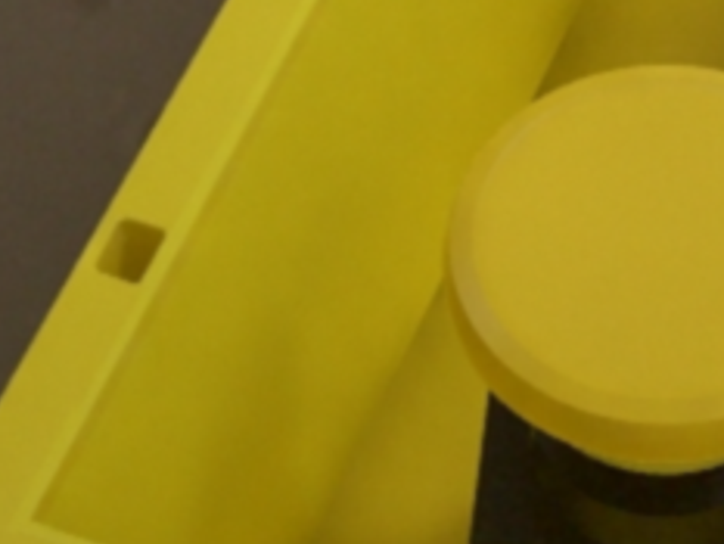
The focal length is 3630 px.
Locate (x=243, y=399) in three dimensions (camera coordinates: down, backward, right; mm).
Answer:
(13, -358, -12)

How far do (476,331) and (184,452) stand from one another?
0.041m

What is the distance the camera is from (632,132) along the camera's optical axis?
0.327m

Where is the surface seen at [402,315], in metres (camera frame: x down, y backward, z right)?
(0.005, -0.400, 0.004)

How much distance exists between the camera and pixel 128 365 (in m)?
0.325

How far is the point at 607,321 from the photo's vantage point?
316 millimetres

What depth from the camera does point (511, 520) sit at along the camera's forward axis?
34.4 cm

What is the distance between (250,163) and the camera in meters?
0.339

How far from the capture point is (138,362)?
327 millimetres

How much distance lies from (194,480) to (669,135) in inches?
2.35

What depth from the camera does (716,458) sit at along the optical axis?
1.071 feet

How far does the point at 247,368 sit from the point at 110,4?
0.326 feet

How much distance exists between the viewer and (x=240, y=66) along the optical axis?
339mm

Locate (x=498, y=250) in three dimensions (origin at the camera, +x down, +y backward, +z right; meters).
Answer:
(-0.002, -0.321, 0.012)

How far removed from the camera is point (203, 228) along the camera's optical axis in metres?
0.332
